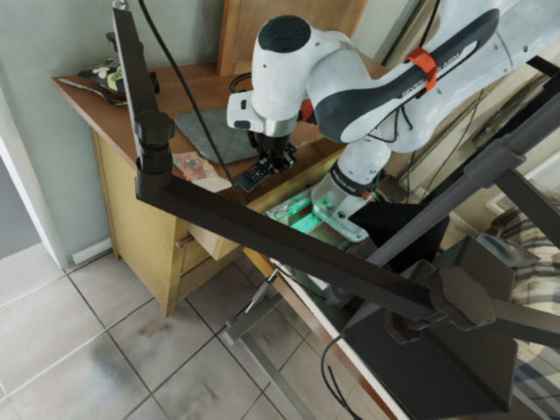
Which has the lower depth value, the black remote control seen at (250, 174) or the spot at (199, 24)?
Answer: The black remote control seen at (250, 174)
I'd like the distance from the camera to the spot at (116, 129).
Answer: 636 millimetres
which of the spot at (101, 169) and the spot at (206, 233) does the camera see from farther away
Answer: The spot at (101, 169)
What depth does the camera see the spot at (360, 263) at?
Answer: 213 millimetres
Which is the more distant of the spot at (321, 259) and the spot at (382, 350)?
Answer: The spot at (382, 350)
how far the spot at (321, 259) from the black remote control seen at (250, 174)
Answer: 487 millimetres
